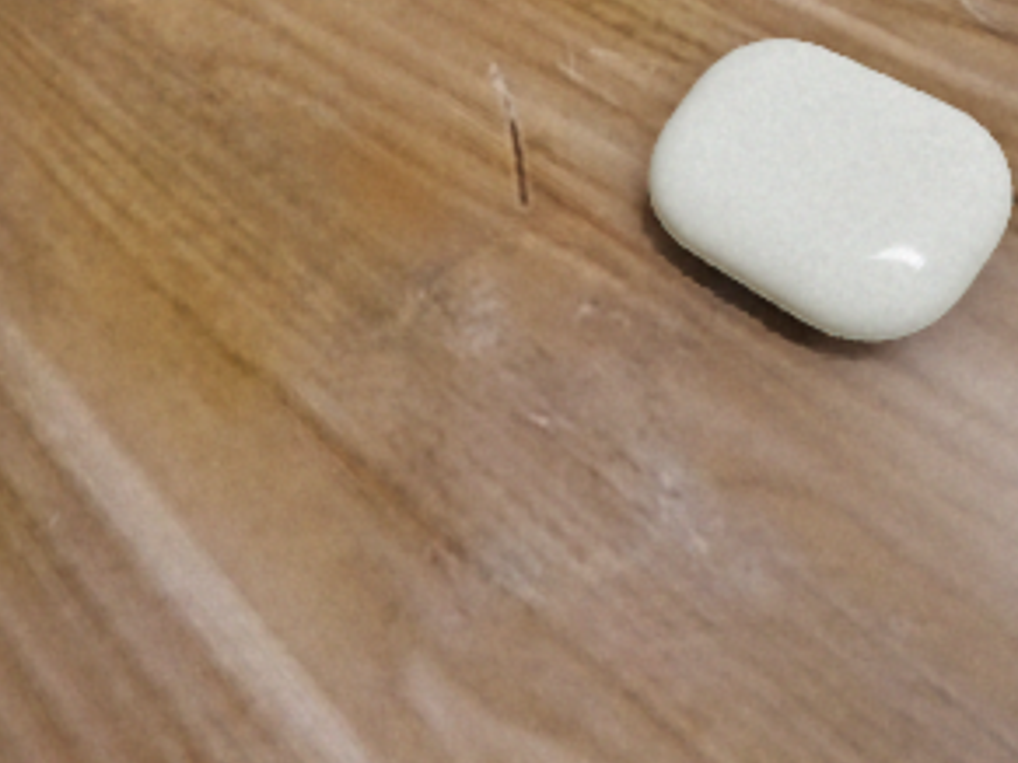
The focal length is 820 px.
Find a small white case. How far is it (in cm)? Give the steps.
Position in the image: (764, 166)
Edge pixels: (673, 112), (982, 266)
Size in pixels = sqrt((982 - 673)**2 + (266 - 112)**2) = 345 px
True size ~ 5.8 cm
Depth = focal length * true size / size in pixels = 820 * 5.8 / 345 = 13.8 cm
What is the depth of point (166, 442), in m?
0.19
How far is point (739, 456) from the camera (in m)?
0.15
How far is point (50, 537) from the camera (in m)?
0.19
